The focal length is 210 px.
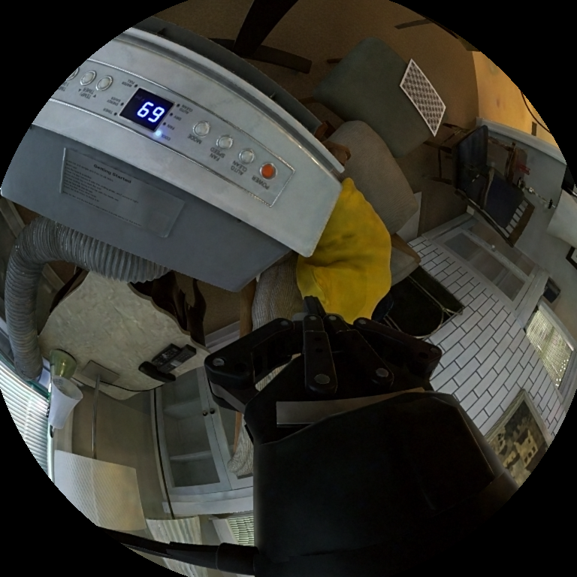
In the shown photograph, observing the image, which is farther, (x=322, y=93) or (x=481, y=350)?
(x=481, y=350)

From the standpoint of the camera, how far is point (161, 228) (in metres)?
0.197

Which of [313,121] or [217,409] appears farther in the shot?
[217,409]

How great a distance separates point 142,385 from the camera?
27.93 inches

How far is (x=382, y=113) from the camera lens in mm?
517

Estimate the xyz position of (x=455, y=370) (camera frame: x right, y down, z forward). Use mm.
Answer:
(930, 453, 848)

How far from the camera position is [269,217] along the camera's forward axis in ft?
0.677

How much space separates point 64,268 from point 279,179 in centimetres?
140.5

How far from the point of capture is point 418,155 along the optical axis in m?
1.093

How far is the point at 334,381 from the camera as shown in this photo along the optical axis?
7.2cm

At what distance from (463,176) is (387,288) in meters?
1.132

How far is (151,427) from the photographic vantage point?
3.364ft

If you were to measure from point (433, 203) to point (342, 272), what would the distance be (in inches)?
67.47

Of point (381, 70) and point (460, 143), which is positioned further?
point (460, 143)

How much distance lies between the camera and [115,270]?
327 millimetres

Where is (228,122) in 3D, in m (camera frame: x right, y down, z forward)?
(-0.052, -0.146, 0.140)

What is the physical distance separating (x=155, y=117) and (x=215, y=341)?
4.814ft
